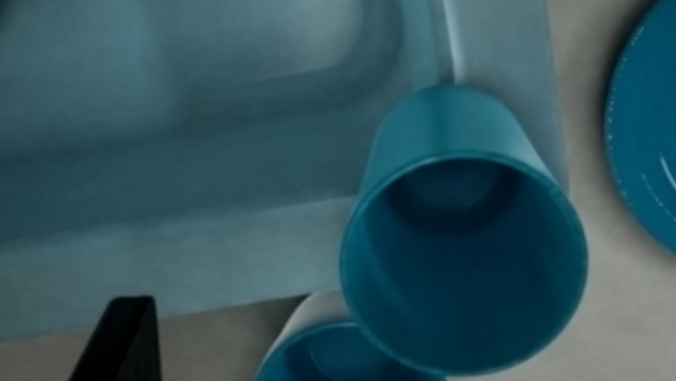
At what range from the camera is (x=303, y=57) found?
0.928 feet

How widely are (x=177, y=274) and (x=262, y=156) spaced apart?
3.4 centimetres

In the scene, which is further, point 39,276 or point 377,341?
point 39,276

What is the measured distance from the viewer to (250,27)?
281 millimetres

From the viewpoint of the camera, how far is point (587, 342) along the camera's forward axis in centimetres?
34.6

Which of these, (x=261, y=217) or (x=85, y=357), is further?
(x=261, y=217)

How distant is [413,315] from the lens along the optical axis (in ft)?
0.671

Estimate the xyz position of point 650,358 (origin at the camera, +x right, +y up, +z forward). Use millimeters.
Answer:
(97, -52, 347)

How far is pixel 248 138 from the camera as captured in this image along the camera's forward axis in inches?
10.74

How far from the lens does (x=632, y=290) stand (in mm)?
340

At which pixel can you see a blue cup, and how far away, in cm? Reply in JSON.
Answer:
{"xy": [444, 211], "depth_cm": 23.9}

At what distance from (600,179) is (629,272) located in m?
0.032

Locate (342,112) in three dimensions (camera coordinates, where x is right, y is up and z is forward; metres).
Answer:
(0.001, 0.019, 0.276)

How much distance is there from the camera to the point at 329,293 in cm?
32.7

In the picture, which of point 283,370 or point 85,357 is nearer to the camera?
point 85,357

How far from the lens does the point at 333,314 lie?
304 mm

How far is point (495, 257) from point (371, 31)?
8.1cm
